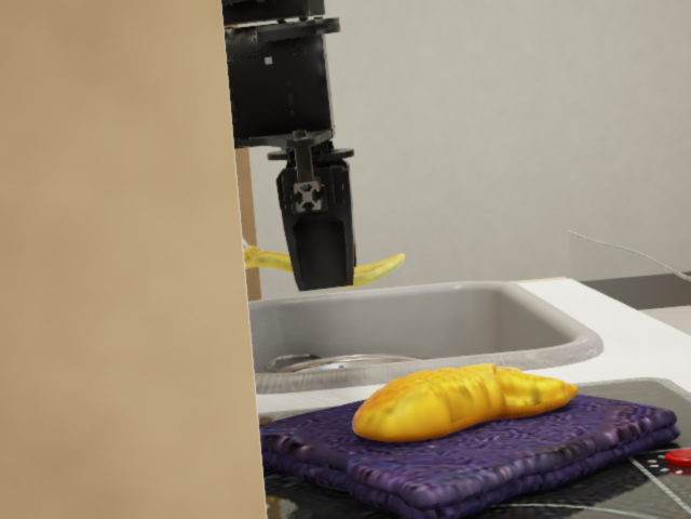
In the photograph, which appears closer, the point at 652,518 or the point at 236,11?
the point at 652,518

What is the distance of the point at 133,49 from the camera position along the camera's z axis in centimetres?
19.3

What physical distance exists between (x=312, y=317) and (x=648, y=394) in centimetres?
33.2

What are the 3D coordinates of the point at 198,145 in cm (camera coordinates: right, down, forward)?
(-2.2, -1.7, 19.5)

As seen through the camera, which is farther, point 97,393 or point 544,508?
point 544,508

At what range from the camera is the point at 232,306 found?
0.198 m

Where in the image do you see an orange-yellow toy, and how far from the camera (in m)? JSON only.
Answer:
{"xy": [470, 393], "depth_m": 0.401}

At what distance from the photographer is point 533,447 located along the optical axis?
375 millimetres

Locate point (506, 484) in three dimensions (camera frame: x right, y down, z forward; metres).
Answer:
(0.045, 0.062, 0.359)

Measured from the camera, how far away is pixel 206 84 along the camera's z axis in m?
0.195

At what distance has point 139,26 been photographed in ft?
0.634

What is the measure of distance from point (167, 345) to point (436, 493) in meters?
0.161

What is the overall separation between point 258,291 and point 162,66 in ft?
2.014

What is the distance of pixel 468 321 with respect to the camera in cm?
78.4

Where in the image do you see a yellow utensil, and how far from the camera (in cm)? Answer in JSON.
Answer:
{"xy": [362, 273], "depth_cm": 54.6}

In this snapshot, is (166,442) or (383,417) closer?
(166,442)

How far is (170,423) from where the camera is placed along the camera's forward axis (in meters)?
0.199

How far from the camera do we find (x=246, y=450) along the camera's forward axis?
200mm

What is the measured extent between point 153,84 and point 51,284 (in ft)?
0.111
